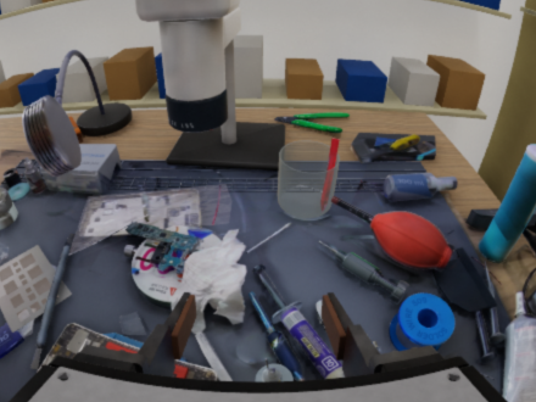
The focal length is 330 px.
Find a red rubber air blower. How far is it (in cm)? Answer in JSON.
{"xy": [387, 229], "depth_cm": 31.9}
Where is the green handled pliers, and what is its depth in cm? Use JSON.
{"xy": [333, 129], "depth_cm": 57.0}
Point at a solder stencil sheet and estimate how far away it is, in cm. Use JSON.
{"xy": [17, 282], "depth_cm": 28.3}
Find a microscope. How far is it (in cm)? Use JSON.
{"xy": [206, 113], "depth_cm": 30.0}
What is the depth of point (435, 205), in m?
0.412
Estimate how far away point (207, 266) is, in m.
0.277
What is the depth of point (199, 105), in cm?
29.3
